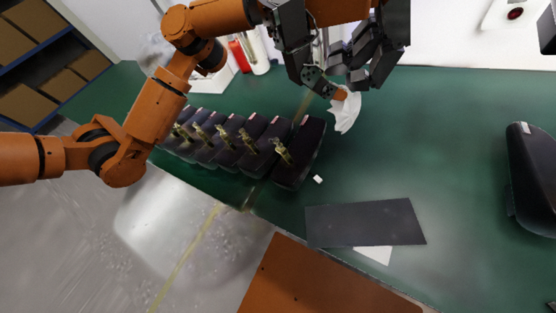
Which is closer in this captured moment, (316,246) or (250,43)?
(316,246)

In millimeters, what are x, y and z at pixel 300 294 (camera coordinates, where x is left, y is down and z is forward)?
(-86, 538, 729)

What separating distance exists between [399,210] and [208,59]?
458 millimetres

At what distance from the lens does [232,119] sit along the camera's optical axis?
567 mm

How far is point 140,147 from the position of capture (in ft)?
1.204

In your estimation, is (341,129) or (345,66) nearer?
(345,66)

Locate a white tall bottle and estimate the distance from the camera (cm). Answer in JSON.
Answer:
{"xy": [255, 53], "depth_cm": 66.1}

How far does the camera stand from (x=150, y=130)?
341 mm

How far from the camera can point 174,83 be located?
334mm

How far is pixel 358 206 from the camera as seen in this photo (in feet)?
1.213

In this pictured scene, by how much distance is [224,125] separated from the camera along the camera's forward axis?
1.824 feet

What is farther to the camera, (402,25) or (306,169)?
(306,169)

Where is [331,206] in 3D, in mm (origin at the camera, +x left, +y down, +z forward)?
(-111, 104, 385)

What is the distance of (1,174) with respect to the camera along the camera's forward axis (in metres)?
0.258

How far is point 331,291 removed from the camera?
0.705 meters

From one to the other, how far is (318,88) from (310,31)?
6.9 centimetres

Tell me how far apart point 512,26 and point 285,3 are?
49.8 centimetres

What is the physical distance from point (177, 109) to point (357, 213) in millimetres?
401
